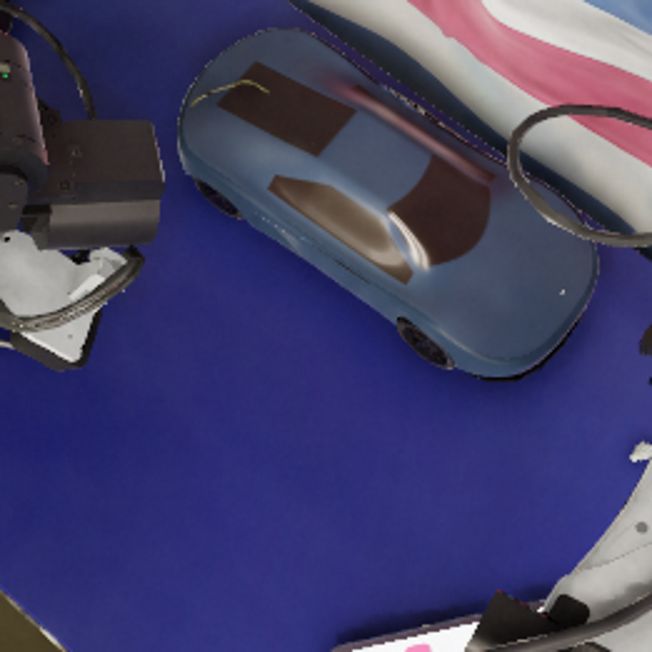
### Depth to the point at column 618, row 640, please.
543 millimeters

### Depth to the point at column 158, row 31, please.
1127 millimeters

### Depth to the point at column 231, row 465, please.
1009 millimeters

### Depth to the point at column 360, row 43, please.
1176 millimeters

### Depth to the point at column 223, row 308, please.
1048 millimeters

### Depth to the point at column 585, row 630, please.
534 millimeters

